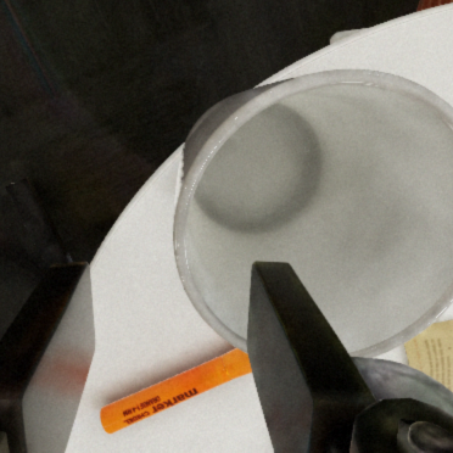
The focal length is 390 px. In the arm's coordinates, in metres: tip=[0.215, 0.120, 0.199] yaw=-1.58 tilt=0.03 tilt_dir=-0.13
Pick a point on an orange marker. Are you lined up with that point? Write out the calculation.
Orange marker: pixel (212, 378)
Going straight down, the gripper lands at: (171, 168)
Error right in the picture ≈ 0.027 m
Error up in the picture ≈ -0.135 m
Picture right, in the arm's axes = (cos(yaw), sin(yaw)) = (cos(-1.58), sin(-1.58)) = (-0.009, -1.000)
Picture up, in the arm's axes = (-sin(yaw), cos(yaw)) = (1.000, -0.009)
Move = error right · picture right + error up · picture up = 0.027 · (-0.009, -1.000) + (-0.135) · (1.000, -0.009) = (-0.135, -0.026) m
Target = tip + move = (0.215, 0.120) + (-0.135, -0.026) = (0.080, 0.094) m
Distance to move = √((-0.135)² + (-0.026)²) = 0.137 m
Lined up (within 0.02 m)? 0.137 ≥ 0.02, so no
